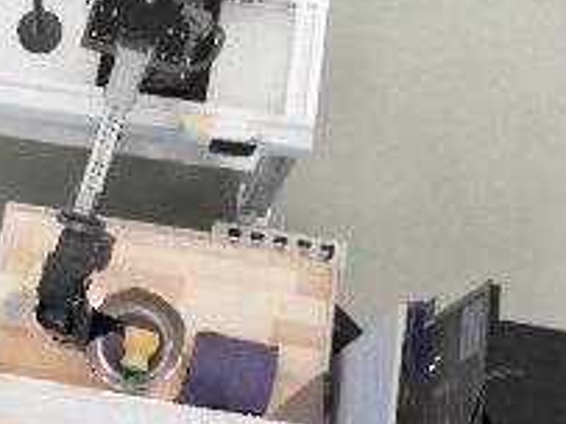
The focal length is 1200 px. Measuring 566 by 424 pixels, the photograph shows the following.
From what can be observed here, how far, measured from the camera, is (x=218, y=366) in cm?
139.9

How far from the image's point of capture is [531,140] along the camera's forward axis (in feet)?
7.006

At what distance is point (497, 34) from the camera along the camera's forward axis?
7.158 ft

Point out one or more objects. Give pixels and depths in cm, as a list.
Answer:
- purple cloth (238, 361): 140.4 cm

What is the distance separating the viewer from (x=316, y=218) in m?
2.036

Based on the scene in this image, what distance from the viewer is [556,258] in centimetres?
208.4
